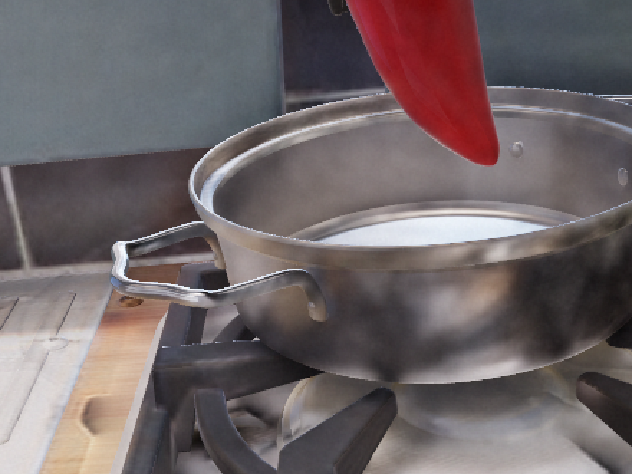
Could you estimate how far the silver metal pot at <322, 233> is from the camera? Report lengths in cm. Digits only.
26.2
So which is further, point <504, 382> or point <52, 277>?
point <52, 277>
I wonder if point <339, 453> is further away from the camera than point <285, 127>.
Nope
